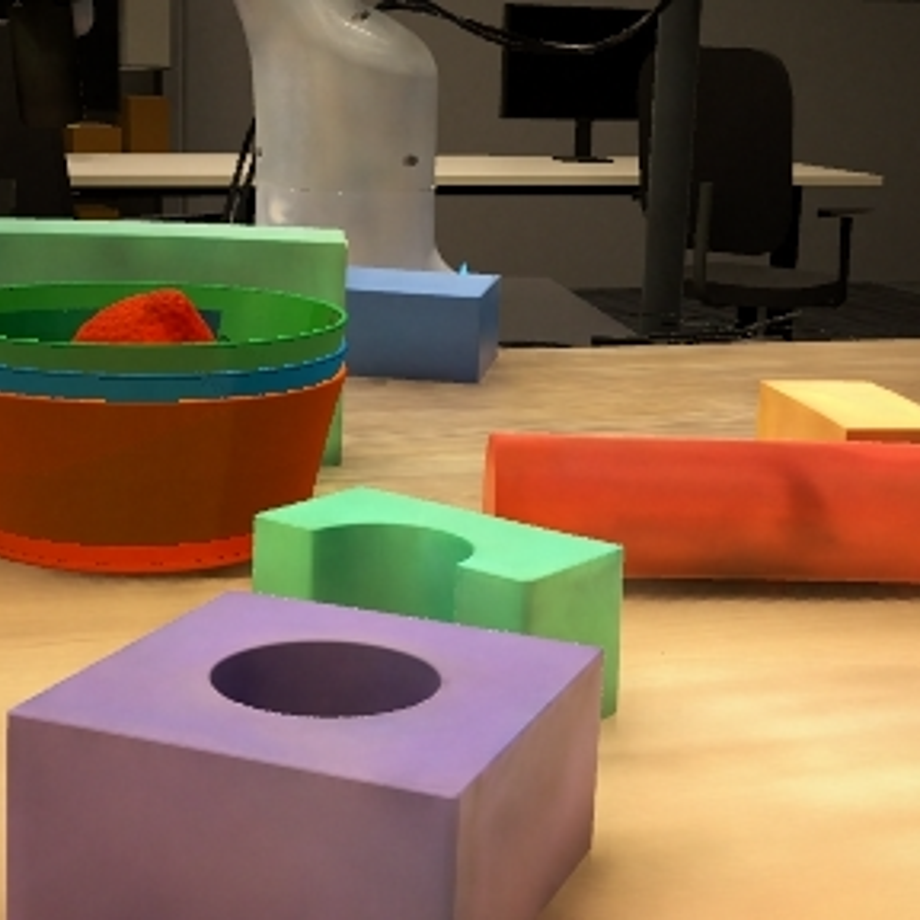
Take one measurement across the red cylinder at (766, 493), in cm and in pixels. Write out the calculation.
True span ≈ 3.7 cm
Edge pixels: (764, 577), (768, 441)
Span in pixels = √((768 - 764)² + (577 - 441)²) = 136 px
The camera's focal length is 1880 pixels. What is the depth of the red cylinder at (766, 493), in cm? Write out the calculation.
Depth = focal length × true span / span in pixels = 1880 × 3.7 / 136 = 51.1 cm
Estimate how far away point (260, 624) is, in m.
0.34
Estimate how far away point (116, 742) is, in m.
0.29
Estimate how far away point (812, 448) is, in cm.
51.2
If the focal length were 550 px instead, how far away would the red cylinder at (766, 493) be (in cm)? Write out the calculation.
Depth = focal length × true span / span in pixels = 550 × 3.7 / 136 = 15.0 cm
